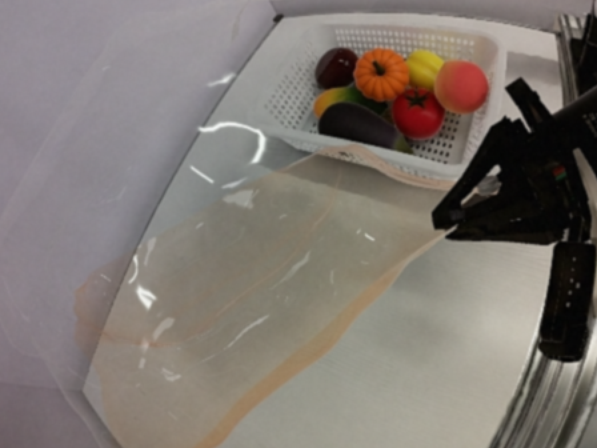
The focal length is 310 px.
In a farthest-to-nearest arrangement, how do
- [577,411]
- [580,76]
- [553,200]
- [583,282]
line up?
[580,76]
[577,411]
[553,200]
[583,282]

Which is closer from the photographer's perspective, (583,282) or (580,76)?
(583,282)

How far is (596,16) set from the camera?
214mm

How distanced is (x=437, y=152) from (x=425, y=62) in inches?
5.44

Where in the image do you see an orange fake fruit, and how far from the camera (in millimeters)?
(388,68), 377 millimeters

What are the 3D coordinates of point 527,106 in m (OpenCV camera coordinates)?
(0.133, -0.068, 0.137)

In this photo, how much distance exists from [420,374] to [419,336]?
47 mm

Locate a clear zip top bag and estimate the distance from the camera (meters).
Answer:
(148, 206), 0.104 meters

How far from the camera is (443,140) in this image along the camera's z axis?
0.411 meters

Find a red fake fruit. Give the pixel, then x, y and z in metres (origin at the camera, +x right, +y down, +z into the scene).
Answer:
(423, 110), at (0.166, -0.152, 0.372)

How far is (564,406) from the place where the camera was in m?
0.226

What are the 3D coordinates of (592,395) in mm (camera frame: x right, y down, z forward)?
(342, 208, 206)

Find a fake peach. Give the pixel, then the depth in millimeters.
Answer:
(456,90), 321 millimeters

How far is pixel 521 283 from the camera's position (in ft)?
1.019

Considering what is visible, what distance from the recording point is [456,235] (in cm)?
19.9

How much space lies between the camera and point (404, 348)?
345mm

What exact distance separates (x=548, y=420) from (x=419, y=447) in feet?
0.527

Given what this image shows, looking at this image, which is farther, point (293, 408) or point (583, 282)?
point (293, 408)

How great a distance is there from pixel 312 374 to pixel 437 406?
0.166 m

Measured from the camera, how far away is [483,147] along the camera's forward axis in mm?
172

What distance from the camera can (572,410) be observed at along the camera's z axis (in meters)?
0.213
